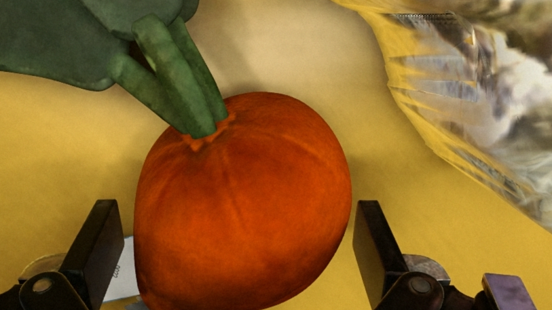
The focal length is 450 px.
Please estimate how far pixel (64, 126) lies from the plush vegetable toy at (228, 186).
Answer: 96 millimeters
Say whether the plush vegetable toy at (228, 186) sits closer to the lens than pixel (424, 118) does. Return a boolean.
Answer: true
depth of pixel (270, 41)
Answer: 185 millimeters
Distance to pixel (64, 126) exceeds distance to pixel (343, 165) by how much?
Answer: 33 millimeters
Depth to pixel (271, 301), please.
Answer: 149 millimeters
